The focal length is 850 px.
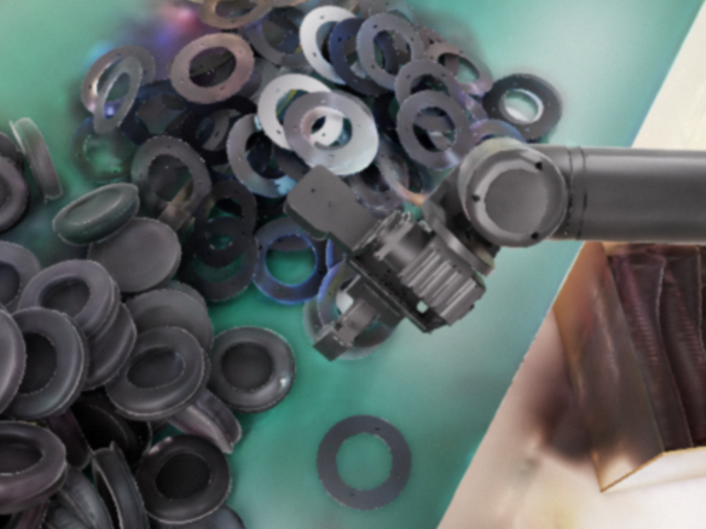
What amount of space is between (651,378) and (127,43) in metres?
1.061

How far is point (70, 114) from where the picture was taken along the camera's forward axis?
1031 millimetres

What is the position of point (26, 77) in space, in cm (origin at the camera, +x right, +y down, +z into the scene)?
(-39.5, -22.7, 105.0)

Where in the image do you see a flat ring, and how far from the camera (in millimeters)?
[190, 91], 957 millimeters

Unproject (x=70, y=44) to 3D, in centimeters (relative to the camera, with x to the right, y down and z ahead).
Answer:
(-35.1, -27.4, 107.6)

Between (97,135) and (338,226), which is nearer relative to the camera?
(338,226)

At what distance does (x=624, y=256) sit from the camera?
1.575 m

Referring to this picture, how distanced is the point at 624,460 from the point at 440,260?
3.188 feet

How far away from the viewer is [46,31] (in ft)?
3.549

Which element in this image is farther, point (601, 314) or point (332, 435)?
point (601, 314)

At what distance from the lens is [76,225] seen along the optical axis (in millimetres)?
909

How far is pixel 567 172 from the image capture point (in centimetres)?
63.3

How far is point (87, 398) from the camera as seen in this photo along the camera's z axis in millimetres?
806

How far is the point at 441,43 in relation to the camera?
43.25 inches

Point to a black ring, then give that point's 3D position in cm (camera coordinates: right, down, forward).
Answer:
(187, 485), at (-15.9, 21.3, 83.4)

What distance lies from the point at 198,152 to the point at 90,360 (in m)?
0.281

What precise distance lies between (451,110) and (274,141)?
22.7 cm

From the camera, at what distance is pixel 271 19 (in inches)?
41.90

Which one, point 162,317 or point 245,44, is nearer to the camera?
point 162,317
